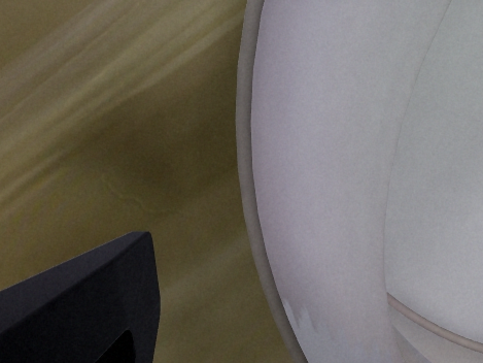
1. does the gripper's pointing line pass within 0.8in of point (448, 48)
no
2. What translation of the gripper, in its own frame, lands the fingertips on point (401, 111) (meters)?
right: 0.011m, up: 0.015m, forward: 0.024m
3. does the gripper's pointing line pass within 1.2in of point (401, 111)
yes
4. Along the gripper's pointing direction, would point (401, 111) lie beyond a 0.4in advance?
yes
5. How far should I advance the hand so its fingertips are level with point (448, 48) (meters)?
0.132m
